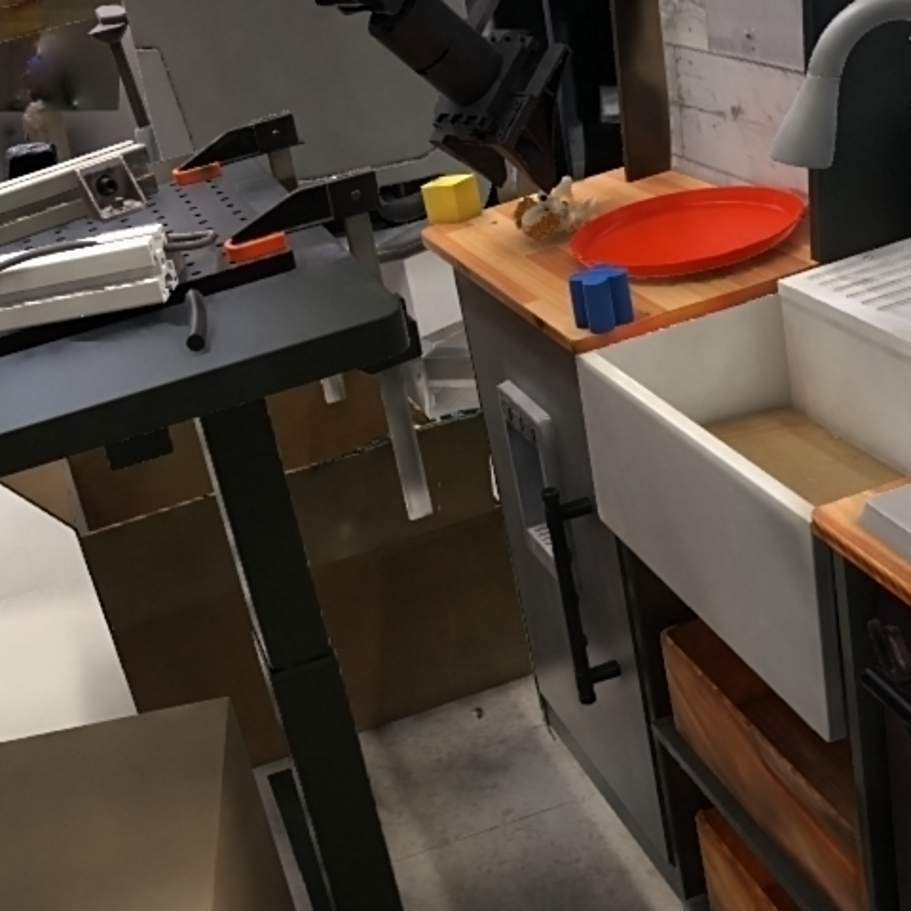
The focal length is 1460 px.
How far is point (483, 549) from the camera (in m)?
1.640
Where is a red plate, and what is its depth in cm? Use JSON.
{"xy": [722, 228], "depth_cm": 120.4}
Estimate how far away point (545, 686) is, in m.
1.564
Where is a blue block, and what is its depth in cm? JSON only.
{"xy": [593, 304], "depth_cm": 106.8}
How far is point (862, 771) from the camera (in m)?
0.849
